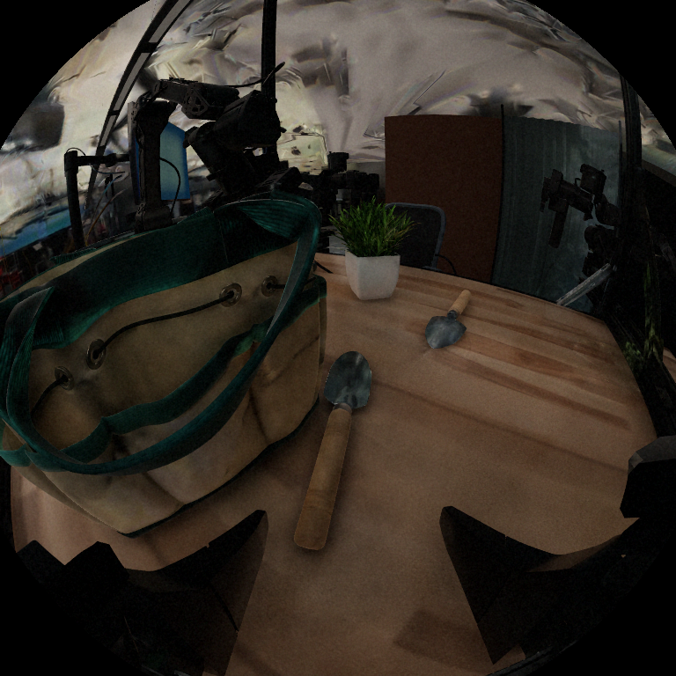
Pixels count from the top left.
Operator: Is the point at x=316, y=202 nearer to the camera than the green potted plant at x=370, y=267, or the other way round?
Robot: the green potted plant at x=370, y=267
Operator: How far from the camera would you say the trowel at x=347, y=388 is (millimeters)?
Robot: about 220mm
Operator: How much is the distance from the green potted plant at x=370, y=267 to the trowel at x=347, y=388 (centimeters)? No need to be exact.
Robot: about 20cm
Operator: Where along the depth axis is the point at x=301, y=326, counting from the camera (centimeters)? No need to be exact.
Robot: about 13cm
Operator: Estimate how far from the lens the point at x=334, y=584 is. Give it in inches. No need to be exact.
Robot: about 4in
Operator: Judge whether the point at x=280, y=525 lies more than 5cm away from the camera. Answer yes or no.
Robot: yes
